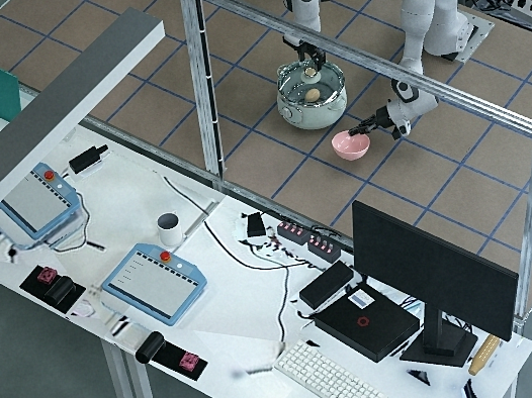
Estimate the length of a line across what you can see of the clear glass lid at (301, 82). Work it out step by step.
True span: about 24.2 cm
Endpoints: (277, 82), (344, 82)
Span in the image = 344 - 277 = 67 px
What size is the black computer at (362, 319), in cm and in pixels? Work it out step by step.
True span: about 26.0 cm
Endpoints: (335, 301), (400, 344)
Span in the image = sqrt((400 - 335)^2 + (344 - 301)^2) = 78 px
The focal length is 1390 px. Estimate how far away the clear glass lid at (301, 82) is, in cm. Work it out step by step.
Depth = focal length * true span / span in the image = 1390 * 24.2 / 67 = 502.1 cm
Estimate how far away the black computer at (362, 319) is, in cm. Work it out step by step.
Depth = focal length * true span / span in the image = 1390 * 26.0 / 78 = 463.3 cm
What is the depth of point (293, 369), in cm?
442.3
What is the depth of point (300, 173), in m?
4.863
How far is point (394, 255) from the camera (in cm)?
412.0
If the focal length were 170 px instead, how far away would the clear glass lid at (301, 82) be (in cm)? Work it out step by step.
Depth = focal length * true span / span in the image = 170 * 24.2 / 67 = 61.4 cm
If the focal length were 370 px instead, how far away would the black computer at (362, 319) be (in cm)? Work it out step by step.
Depth = focal length * true span / span in the image = 370 * 26.0 / 78 = 123.3 cm
